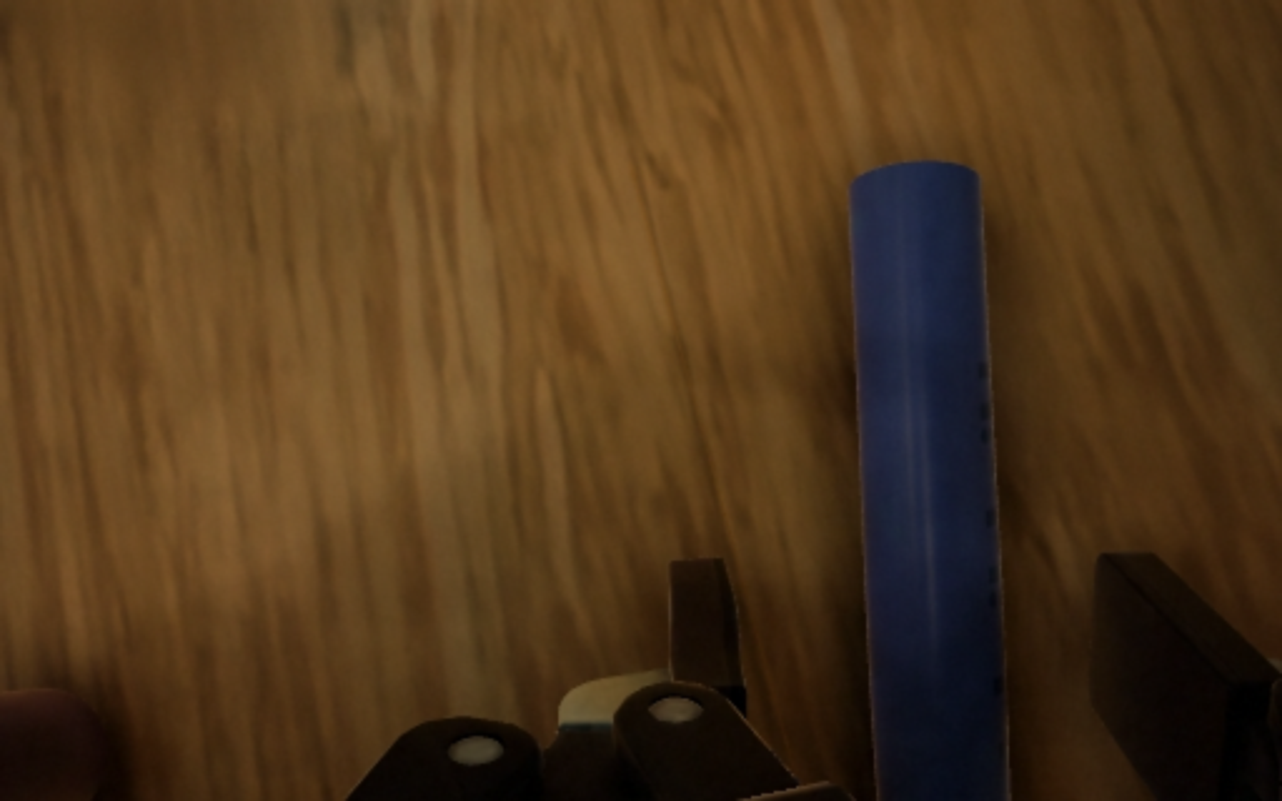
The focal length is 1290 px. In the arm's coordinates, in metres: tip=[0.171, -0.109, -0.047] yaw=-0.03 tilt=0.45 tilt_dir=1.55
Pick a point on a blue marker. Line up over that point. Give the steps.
Blue marker: pixel (897, 391)
Where the gripper would land: (886, 622)
Offset right in the picture ≈ 0.000 m
Offset up in the picture ≈ 0.030 m
Picture right, in the arm's axes = (cos(yaw), sin(yaw)) = (cos(-0.03), sin(-0.03)) = (1.000, -0.030)
Picture up, in the arm's axes = (-sin(yaw), cos(yaw)) = (0.030, 1.000)
Move = offset right · picture right + offset up · picture up = 0.000 · (1.000, -0.030) + 0.030 · (0.030, 1.000) = (0.001, 0.030) m
Goal = tip + move = (0.171, -0.109) + (0.001, 0.030) = (0.172, -0.079) m
Length of the move = √(0.001² + 0.030²) = 0.030 m
Already lined up (within 0.02 m)? 0.030 ≥ 0.02, so no
